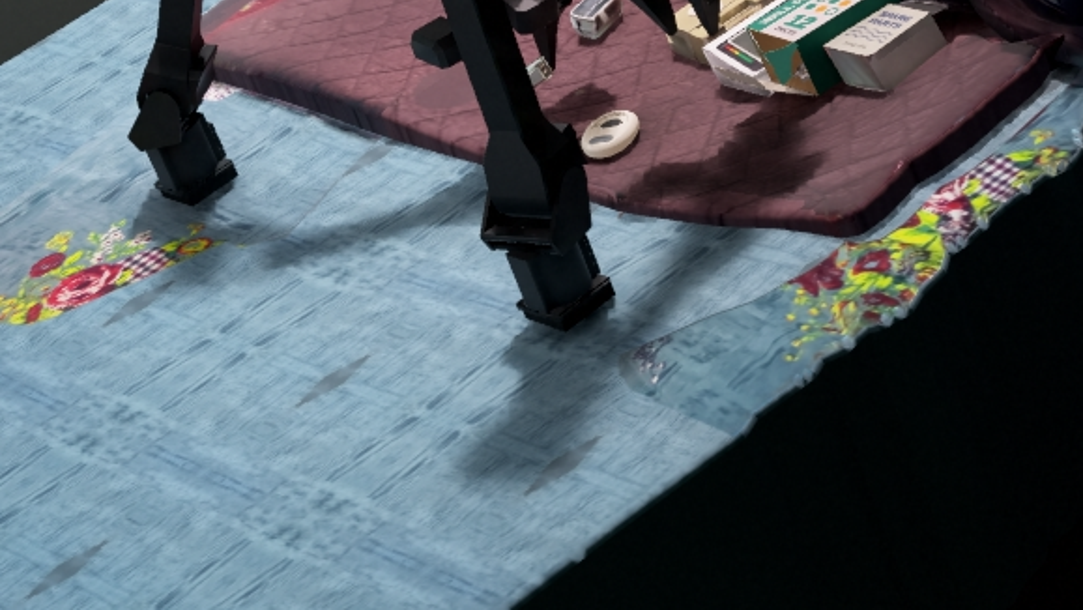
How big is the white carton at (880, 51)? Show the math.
Real span ≈ 9.9 cm
Edge pixels: (841, 77), (932, 19)
Apparent span = √((932 − 841)² + (77 − 19)²) = 108 px
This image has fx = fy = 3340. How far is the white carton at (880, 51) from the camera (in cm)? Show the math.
Depth = focal length × real span ÷ apparent span = 3340 × 9.9 ÷ 108 = 306.2 cm
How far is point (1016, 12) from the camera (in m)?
3.04
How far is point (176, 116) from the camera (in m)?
3.33
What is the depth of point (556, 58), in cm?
339.9
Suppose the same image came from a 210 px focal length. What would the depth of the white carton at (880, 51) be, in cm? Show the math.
Depth = focal length × real span ÷ apparent span = 210 × 9.9 ÷ 108 = 19.2 cm
